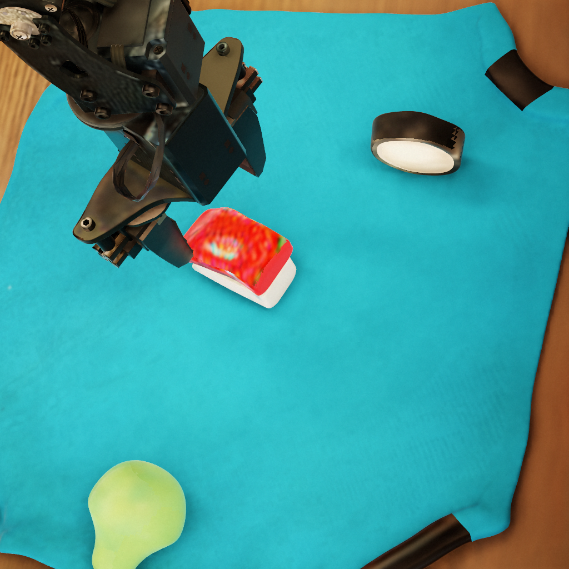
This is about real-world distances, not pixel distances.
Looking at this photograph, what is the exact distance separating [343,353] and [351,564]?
0.316 ft

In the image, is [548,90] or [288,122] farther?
[288,122]

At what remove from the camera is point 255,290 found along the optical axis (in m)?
0.57

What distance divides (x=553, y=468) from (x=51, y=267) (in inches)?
10.62

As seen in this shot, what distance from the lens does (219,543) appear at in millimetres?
551

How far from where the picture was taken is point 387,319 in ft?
1.87

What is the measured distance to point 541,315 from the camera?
54.7 cm

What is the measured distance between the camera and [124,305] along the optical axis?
61.4 centimetres

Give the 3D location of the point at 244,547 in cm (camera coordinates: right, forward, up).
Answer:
(-1.7, 54.6, -11.3)

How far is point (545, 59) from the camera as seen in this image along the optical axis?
60.0cm

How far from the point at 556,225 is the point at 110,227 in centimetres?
20.0

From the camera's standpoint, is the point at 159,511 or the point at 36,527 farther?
the point at 36,527

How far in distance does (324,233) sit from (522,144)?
0.10m

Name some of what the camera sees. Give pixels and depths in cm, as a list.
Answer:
- green pear (141, 524): 52.6 cm

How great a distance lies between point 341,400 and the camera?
56.0 cm

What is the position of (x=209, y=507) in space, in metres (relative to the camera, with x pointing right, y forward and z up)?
(-0.033, 0.559, -0.099)

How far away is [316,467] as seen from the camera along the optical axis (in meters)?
0.55

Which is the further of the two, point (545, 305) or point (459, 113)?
point (459, 113)
